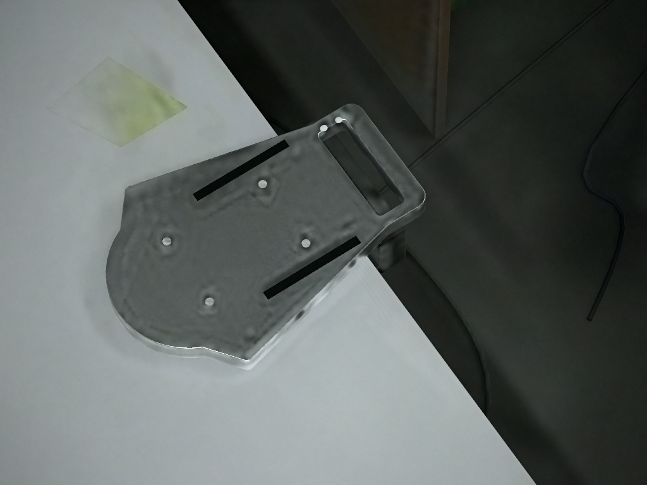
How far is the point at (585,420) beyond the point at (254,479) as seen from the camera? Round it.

3 ft.

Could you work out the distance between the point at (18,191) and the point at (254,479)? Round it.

About 1 ft apart.

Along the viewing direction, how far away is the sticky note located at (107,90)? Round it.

The depth is 8 ft.

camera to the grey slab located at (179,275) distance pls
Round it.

7 ft, roughly.

